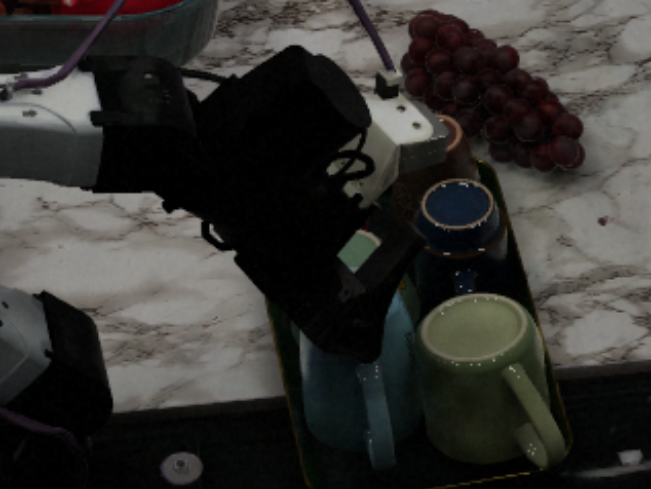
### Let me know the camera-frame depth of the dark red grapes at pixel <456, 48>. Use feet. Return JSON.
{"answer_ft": 9.7}

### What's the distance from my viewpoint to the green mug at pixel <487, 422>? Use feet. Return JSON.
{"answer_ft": 8.8}

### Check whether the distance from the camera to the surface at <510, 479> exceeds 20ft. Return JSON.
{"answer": false}

